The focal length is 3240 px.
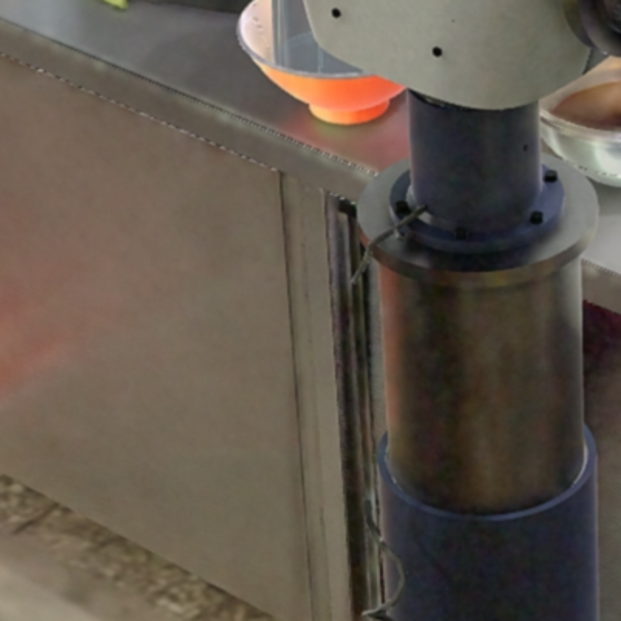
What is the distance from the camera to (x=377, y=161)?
3.017 meters

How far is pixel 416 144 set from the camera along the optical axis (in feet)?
8.015

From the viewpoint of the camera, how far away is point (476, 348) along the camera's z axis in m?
2.479

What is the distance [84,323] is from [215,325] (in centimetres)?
21.6

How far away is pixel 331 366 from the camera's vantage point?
3.185 meters

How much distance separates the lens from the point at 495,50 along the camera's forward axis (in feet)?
7.486

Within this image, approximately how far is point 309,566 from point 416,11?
117.2cm

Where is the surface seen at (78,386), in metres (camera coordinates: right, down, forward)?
(-0.251, 0.083, 3.510)

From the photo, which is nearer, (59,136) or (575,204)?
(575,204)

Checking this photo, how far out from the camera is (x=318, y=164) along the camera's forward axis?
304.7cm

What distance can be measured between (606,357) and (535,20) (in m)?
0.690

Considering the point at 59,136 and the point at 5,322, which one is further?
the point at 5,322

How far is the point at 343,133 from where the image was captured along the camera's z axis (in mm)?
3063

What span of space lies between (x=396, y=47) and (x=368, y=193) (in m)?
0.213

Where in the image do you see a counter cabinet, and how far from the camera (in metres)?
(91, 326), 3.439 metres

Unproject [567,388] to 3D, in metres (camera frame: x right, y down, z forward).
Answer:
(0.202, 0.061, 2.540)

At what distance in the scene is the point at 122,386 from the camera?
11.323 ft

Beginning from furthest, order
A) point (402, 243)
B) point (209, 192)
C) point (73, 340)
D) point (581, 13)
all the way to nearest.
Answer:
point (73, 340), point (209, 192), point (402, 243), point (581, 13)
